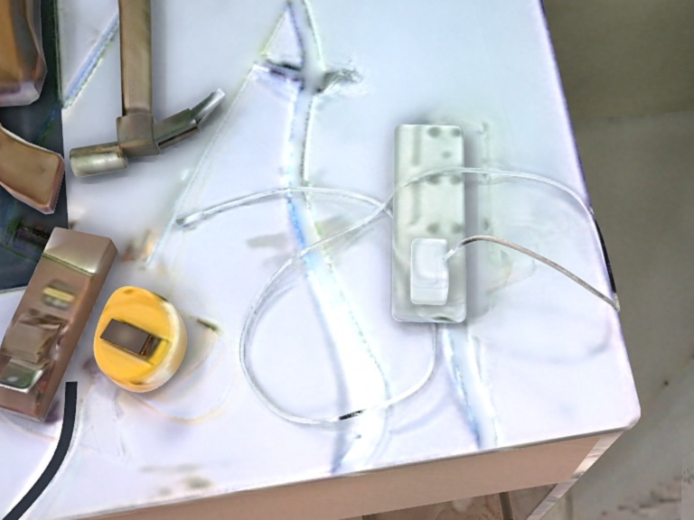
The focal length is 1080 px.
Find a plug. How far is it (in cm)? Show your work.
Position in the image: (429, 284)
Endpoints: (411, 271), (449, 271)
Span in the image = 449 - 411 = 38 px
Physical span: about 2.5 cm
Depth = focal length * physical span / span in the image = 1080 * 2.5 / 38 = 71.1 cm
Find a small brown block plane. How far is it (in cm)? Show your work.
Position in the image: (58, 284)
Endpoints: (9, 412), (87, 232)
Span in the image = sqrt((87 - 9)^2 + (412 - 232)^2) = 196 px
Physical span: about 13.2 cm
Depth = focal length * physical span / span in the image = 1080 * 13.2 / 196 = 72.7 cm
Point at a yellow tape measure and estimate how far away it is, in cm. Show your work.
Position in the image: (148, 329)
Endpoints: (121, 387), (158, 294)
Span in the image = sqrt((158 - 121)^2 + (387 - 294)^2) = 100 px
Physical span: about 6.7 cm
Depth = focal length * physical span / span in the image = 1080 * 6.7 / 100 = 72.4 cm
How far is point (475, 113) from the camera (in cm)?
82.0
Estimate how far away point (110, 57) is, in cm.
83.0
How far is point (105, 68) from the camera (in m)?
0.827
